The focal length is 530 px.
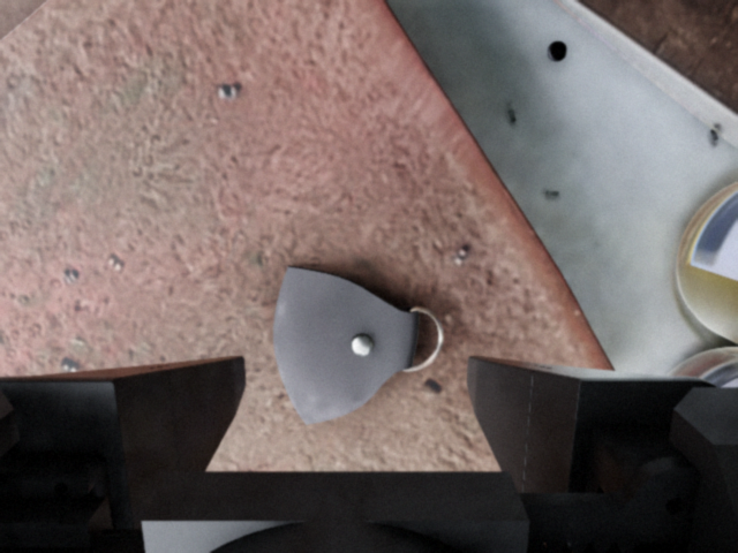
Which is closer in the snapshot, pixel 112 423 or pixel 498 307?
pixel 112 423

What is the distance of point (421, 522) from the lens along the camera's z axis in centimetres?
6.6

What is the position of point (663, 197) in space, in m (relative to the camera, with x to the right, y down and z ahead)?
(0.136, -0.037, 0.248)

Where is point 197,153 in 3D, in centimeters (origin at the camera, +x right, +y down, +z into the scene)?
(-5.8, -4.2, 18.2)

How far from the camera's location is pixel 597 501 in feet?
0.282

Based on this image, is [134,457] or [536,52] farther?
[536,52]

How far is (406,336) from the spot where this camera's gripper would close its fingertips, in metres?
0.024

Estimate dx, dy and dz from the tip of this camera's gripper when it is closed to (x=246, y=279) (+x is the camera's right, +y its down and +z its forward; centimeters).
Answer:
(-4.0, -2.9, 1.8)

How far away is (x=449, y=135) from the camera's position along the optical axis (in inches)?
7.06

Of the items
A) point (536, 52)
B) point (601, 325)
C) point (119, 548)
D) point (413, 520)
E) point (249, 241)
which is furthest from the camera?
point (601, 325)

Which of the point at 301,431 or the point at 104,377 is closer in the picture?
the point at 104,377

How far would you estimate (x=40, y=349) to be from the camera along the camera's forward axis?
0.201m

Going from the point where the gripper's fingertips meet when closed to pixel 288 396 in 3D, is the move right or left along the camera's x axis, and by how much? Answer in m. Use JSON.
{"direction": "left", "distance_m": 0.027}

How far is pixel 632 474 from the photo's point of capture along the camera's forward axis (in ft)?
0.290

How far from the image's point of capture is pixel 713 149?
24.3cm

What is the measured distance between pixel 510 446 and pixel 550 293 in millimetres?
75

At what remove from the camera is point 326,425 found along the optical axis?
0.683 ft

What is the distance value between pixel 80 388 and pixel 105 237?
10.3 centimetres

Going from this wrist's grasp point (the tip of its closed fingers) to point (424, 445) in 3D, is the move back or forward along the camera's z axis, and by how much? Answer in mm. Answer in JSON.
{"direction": "forward", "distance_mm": 35}

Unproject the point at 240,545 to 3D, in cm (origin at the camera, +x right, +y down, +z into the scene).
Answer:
(-1.6, 3.3, 6.5)

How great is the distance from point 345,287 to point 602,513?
118 mm

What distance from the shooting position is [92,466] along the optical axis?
10.0 centimetres

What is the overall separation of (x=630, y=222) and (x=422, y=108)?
0.430 feet

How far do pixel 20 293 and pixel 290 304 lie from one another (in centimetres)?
9.9

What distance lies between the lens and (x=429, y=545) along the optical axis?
0.065 metres

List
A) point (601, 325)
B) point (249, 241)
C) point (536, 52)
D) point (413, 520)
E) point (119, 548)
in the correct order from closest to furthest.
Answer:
point (413, 520), point (119, 548), point (249, 241), point (536, 52), point (601, 325)

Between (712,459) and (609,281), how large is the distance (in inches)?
7.52
